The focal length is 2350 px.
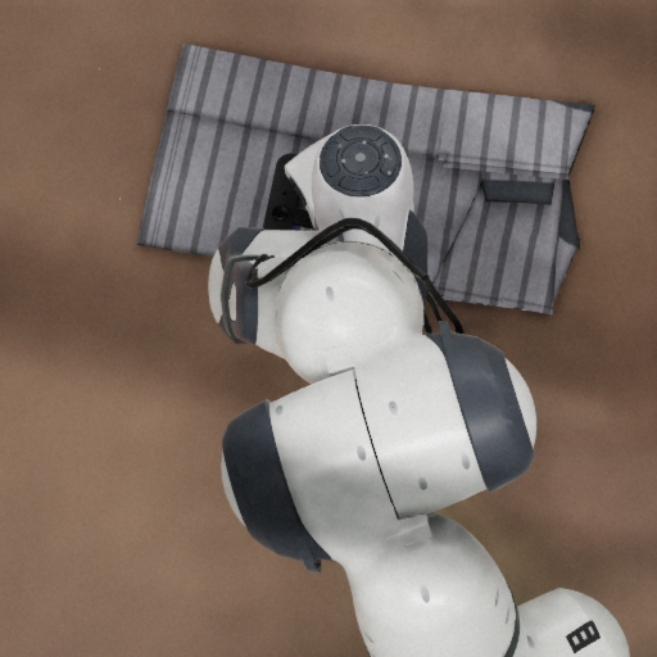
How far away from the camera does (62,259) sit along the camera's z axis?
91.52 inches

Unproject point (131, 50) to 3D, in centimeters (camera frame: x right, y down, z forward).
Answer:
(-19.9, -28.1, 237.9)

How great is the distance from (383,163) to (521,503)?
451mm

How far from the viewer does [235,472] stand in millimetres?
1588

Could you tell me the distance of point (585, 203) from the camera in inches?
91.46

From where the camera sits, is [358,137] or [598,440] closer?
[358,137]

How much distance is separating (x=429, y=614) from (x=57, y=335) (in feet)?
2.684

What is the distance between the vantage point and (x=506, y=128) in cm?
232.3

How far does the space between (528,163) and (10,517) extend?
61.0 cm

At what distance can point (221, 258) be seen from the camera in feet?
6.452

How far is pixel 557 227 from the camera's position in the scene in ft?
7.571

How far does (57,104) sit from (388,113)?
334mm

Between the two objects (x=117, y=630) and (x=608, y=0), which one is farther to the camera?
(x=608, y=0)

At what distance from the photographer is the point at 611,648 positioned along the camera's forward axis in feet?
5.955

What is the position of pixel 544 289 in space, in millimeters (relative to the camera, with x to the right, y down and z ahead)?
(211, -38, 2293)

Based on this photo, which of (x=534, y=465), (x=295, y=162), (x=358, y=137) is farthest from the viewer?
(x=534, y=465)

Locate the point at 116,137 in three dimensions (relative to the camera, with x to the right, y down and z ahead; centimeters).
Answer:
(-21.3, -19.1, 235.5)

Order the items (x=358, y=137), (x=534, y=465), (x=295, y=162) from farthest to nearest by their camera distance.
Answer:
(x=534, y=465) > (x=295, y=162) > (x=358, y=137)

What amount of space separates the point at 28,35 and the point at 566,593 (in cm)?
89.1

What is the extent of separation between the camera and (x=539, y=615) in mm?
1826

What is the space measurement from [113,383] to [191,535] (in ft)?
0.559

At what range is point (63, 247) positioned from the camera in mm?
2328

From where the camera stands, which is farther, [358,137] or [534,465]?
[534,465]
